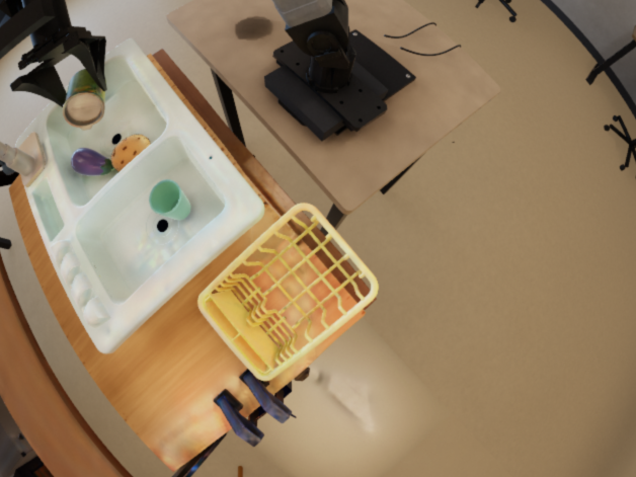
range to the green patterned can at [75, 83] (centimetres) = 27.2
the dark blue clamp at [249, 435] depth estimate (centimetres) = 30.0
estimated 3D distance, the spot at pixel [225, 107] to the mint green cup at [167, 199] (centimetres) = 65.3
